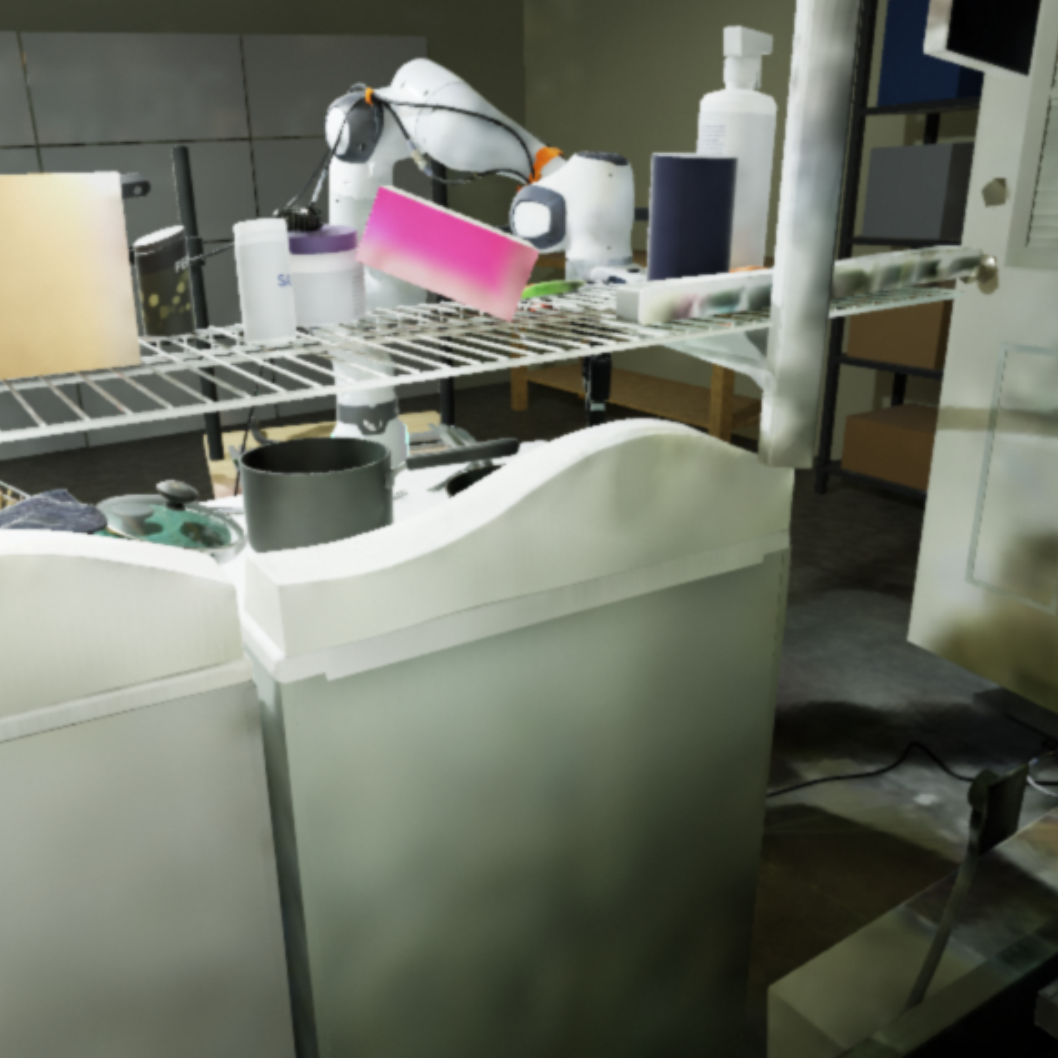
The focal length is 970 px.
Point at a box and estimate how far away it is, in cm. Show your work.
Pixel: (419, 224)
Edge pixels: (367, 220), (525, 284)
Apparent span = √((525 − 367)² + (284 − 220)²) = 170 px
Actual span ≈ 14.6 cm
Depth = focal length × actual span / apparent span = 970 × 14.6 / 170 = 83.3 cm
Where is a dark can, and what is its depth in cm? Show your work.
Pixel: (693, 193)
Edge pixels: (649, 216), (732, 219)
Apparent span = √((732 − 649)² + (219 − 216)²) = 83 px
Actual span ≈ 8.1 cm
Depth = focal length × actual span / apparent span = 970 × 8.1 / 83 = 94.7 cm
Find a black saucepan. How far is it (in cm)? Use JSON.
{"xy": [279, 517], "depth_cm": 114.2}
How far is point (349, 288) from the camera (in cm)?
88.0
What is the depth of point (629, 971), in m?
1.334
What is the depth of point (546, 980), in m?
1.261
